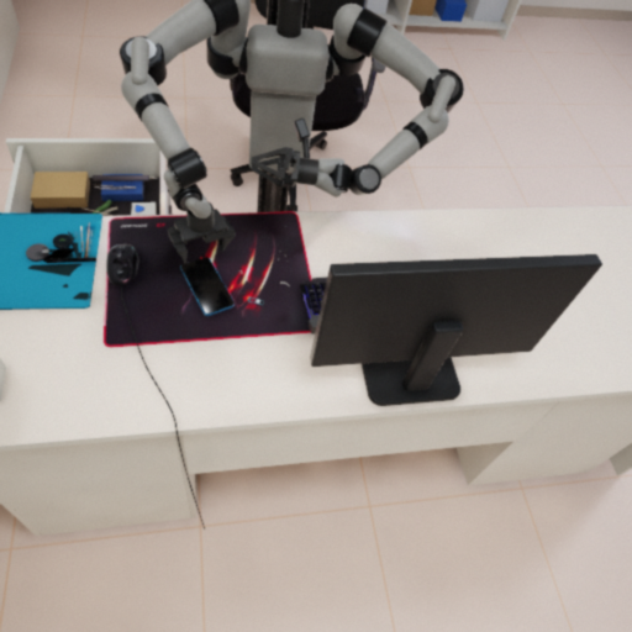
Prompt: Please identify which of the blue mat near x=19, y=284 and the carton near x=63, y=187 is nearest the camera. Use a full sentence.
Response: Depth-wise, of the blue mat near x=19, y=284 and the carton near x=63, y=187, the nearer is the blue mat.

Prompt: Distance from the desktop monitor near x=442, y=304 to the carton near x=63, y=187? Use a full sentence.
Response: The distance separating the carton near x=63, y=187 and the desktop monitor near x=442, y=304 is roughly 1.22 m.

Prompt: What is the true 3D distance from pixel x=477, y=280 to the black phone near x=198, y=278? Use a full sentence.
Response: Taking depth into account, pixel x=477, y=280 and the black phone near x=198, y=278 are 0.69 m apart.

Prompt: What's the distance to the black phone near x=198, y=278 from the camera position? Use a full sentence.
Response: From the lens, the black phone near x=198, y=278 is about 1.40 m away.

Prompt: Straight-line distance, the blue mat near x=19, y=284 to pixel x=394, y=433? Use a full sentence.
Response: The distance separating the blue mat near x=19, y=284 and pixel x=394, y=433 is roughly 0.97 m.

